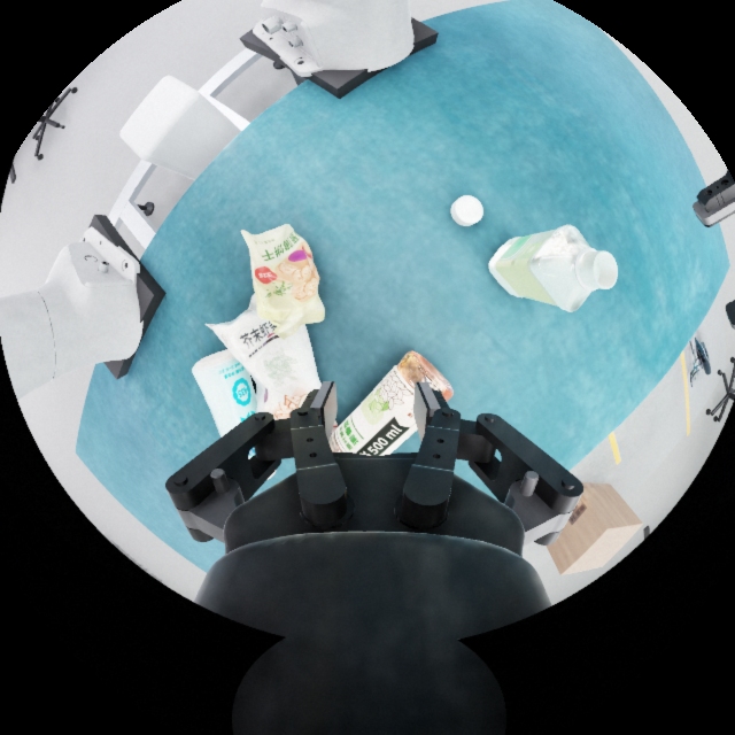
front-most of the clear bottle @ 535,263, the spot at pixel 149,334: The clear bottle @ 535,263
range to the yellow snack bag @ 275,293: 0.237 meters
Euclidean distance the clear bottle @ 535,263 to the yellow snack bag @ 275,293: 0.218 meters
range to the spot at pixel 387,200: 0.271 meters
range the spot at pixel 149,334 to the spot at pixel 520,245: 0.481 meters
